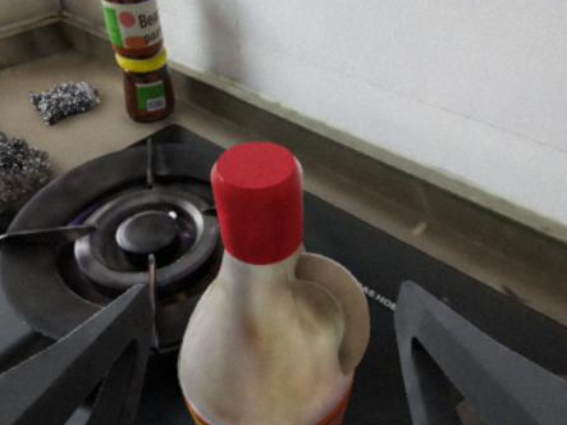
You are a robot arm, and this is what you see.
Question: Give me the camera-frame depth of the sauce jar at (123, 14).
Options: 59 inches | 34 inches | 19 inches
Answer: 19 inches

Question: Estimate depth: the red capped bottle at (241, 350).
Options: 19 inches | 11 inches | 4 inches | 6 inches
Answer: 6 inches

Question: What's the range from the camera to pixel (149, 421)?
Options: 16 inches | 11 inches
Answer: 11 inches

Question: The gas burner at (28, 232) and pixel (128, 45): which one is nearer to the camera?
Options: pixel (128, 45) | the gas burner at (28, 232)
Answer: the gas burner at (28, 232)

